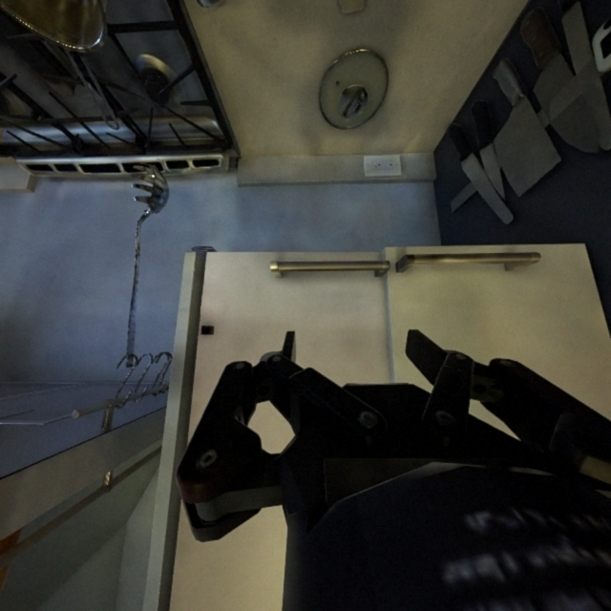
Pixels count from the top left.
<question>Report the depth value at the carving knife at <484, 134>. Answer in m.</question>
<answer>About 0.467 m</answer>
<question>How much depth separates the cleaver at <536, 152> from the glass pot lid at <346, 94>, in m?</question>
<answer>About 0.147 m</answer>
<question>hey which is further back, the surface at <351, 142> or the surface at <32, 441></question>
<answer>The surface at <351, 142></answer>
